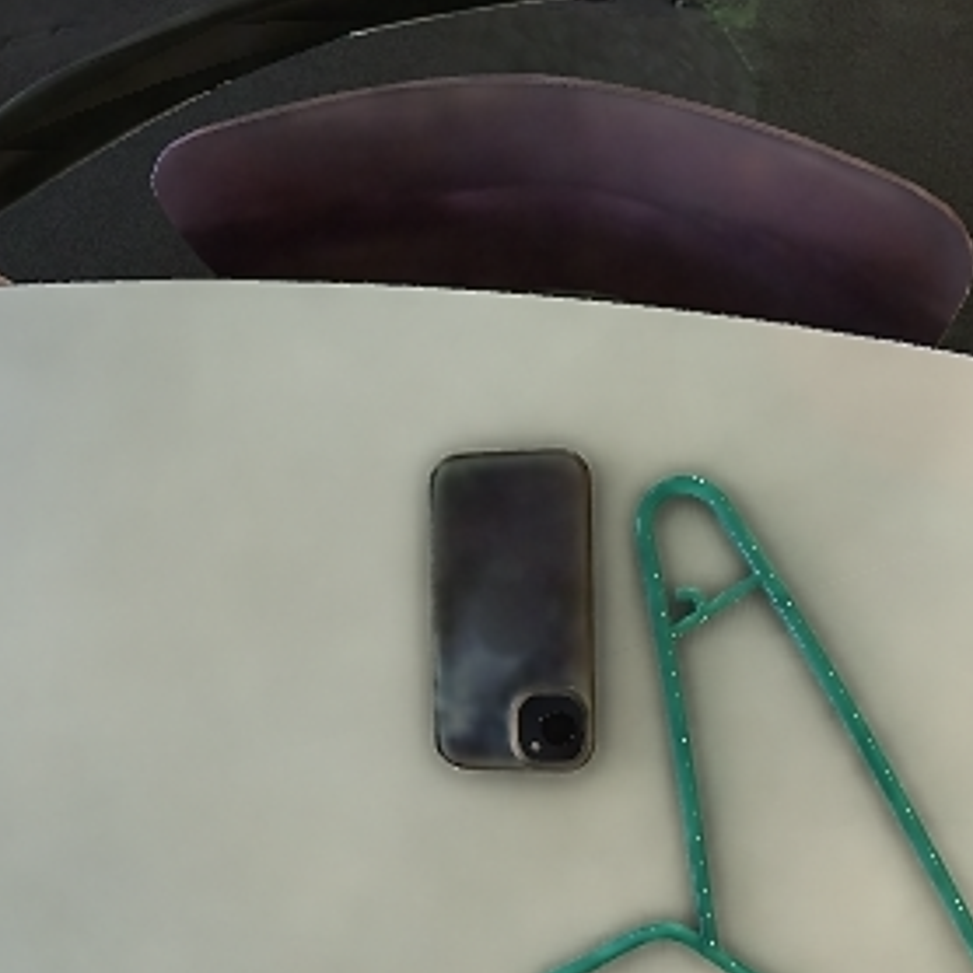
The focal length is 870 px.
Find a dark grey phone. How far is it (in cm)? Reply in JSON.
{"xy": [530, 656], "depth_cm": 40.7}
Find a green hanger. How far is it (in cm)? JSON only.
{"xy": [796, 621], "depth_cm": 38.4}
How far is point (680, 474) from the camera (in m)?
0.40
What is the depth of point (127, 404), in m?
0.46
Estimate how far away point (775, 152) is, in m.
0.38
